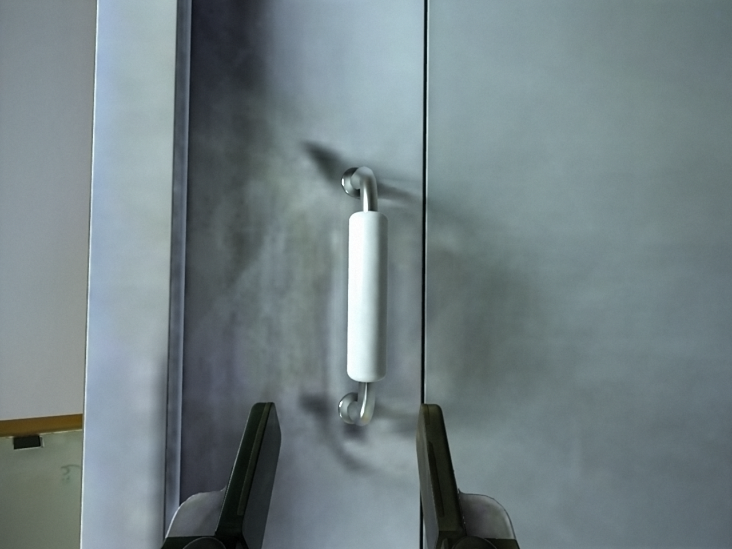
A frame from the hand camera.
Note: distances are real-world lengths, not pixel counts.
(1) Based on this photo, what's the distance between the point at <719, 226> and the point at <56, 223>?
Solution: Around 50.4 cm.
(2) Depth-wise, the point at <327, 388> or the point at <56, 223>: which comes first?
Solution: It looks like the point at <327, 388> is nearer.
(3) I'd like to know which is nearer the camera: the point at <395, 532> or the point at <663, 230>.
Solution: The point at <395, 532> is the nearer one.
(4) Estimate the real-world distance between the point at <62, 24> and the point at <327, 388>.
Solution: ~35.5 cm
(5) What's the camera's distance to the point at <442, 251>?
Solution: About 21.2 cm from the camera.
